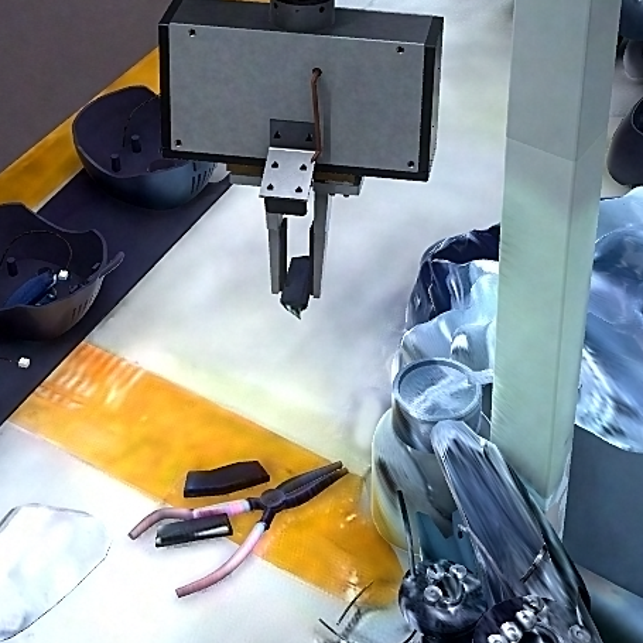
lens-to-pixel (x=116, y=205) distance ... 1273 millimeters
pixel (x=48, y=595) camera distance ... 1034 millimeters
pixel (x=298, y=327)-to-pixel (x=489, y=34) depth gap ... 229 millimeters
